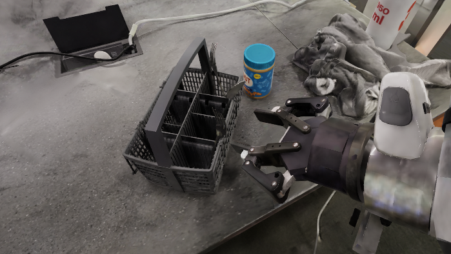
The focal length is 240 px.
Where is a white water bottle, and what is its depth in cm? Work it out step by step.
Location: (395, 7)
Edge pixels: (378, 1), (407, 16)
Size in pixels = √((407 - 378)² + (16 - 1)²) = 33 px
Actual size ≈ 9.2 cm
Distance from the camera = focal length · actual size / size in pixels = 240 · 9.2 / 33 = 66.9 cm
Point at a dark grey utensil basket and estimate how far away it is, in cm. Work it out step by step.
Location: (196, 115)
Edge pixels: (165, 187), (207, 51)
Size in pixels = √((207 - 165)² + (187 - 51)²) = 142 px
Actual size ≈ 27.2 cm
Distance from the camera = focal length · actual size / size in pixels = 240 · 27.2 / 142 = 46.0 cm
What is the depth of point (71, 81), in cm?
64.3
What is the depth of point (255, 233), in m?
1.292
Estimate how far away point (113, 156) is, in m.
0.514
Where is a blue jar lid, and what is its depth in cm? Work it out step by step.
Location: (256, 55)
Edge pixels: (244, 56), (274, 56)
Size in pixels = 274 - 244 = 30 px
Actual size ≈ 7.0 cm
Distance from the camera = focal length · actual size / size in pixels = 240 · 7.0 / 30 = 56.0 cm
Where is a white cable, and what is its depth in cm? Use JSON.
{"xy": [134, 25], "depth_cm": 76.3}
